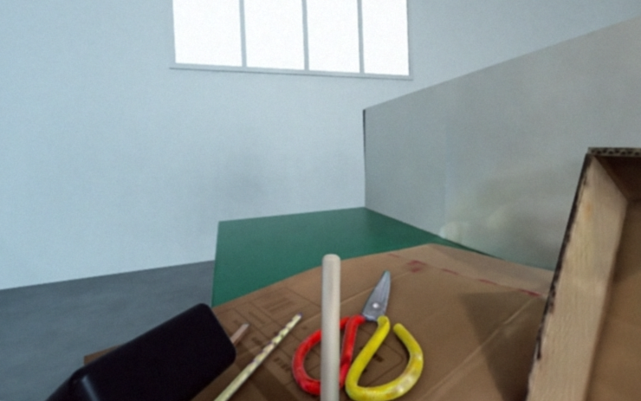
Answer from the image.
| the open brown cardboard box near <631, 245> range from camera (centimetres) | 27.0 |
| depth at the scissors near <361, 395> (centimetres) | 27.9 |
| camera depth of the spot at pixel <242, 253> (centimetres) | 88.0 |
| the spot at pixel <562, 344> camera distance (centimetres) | 25.5 |
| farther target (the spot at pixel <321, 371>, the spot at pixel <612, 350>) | spot at pixel <612, 350> |
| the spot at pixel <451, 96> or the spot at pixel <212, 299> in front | spot at pixel <212, 299> |
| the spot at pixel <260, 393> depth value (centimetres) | 30.7 |
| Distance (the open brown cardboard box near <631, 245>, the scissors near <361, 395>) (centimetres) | 26.0 |
